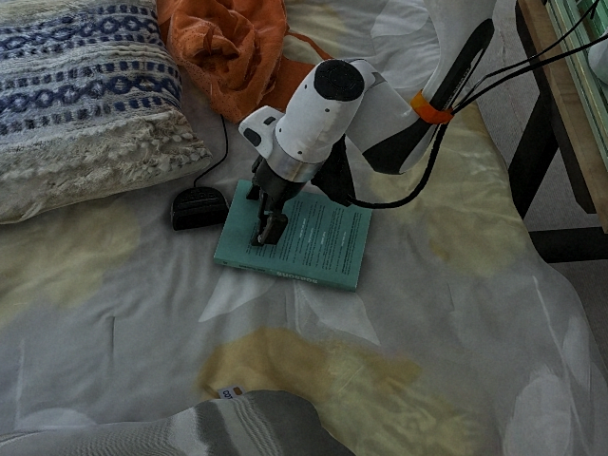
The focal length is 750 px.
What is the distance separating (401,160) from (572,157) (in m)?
0.49

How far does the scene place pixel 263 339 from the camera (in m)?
1.16

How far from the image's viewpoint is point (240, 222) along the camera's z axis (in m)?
1.26

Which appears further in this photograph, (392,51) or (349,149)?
(392,51)

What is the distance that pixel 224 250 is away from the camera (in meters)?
1.23

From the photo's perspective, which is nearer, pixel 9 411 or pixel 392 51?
pixel 9 411

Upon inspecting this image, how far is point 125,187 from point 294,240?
29.3cm

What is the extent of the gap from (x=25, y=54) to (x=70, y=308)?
1.500 feet

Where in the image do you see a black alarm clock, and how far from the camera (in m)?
(200, 200), 1.272 m

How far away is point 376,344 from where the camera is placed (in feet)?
3.85

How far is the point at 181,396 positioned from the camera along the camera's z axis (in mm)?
1122

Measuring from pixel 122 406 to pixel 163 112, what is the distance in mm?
480

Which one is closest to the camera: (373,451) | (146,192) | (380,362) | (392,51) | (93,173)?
(373,451)

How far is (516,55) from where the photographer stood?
8.053 ft

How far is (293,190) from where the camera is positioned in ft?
3.71

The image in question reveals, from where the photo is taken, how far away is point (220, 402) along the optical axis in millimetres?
1028

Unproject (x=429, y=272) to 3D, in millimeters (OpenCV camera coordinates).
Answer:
(206, 72, 1233)

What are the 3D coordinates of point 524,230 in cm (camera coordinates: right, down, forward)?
(38.5, 0.4, 131.5)
